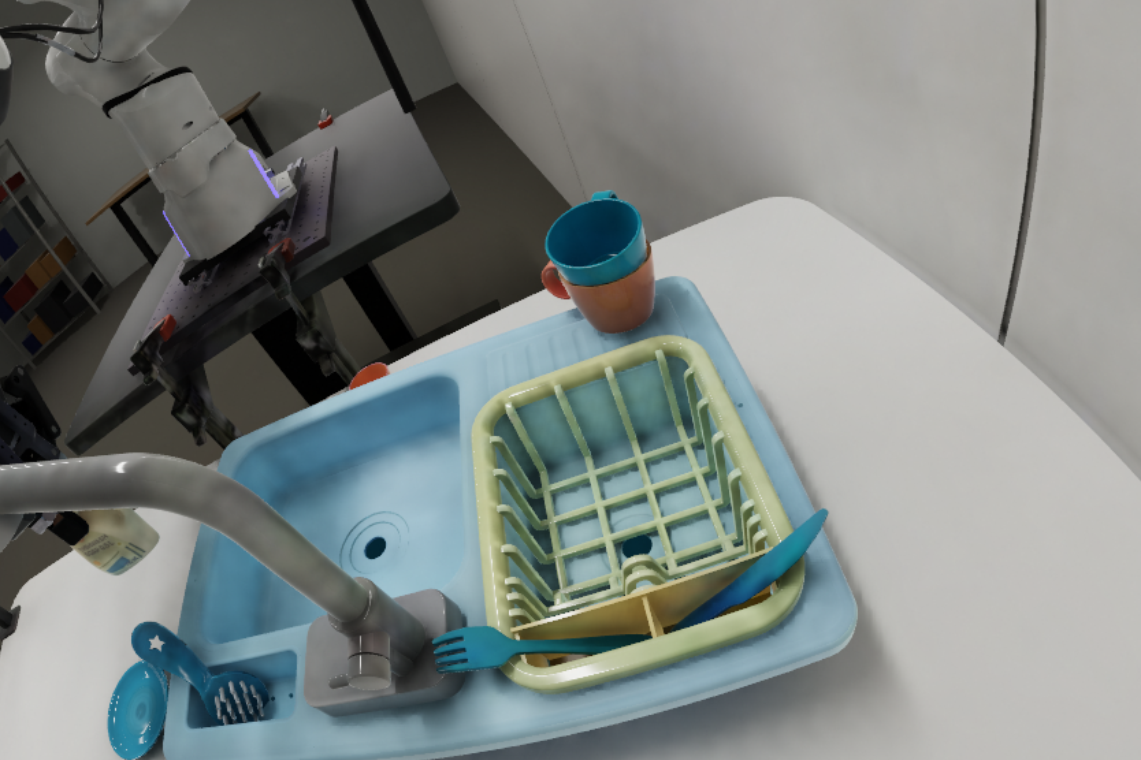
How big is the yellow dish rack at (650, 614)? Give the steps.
True size ≈ 14.0 cm
Opposite edges: (481, 560), (764, 466)
Apparent size = √((764 − 481)² + (560 − 466)²) = 298 px
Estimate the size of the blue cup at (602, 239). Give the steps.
True size ≈ 5.6 cm
Opposite edges: (558, 269), (640, 214)
Apparent size = √((640 − 558)² + (269 − 214)²) = 99 px
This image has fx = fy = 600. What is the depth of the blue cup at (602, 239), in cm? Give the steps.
Depth = focal length × true size / apparent size = 600 × 5.6 / 99 = 33.9 cm
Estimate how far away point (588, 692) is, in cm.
23.0
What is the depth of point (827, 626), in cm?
21.8
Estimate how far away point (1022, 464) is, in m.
0.33
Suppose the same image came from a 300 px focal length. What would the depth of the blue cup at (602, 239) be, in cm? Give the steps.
Depth = focal length × true size / apparent size = 300 × 5.6 / 99 = 17.0 cm
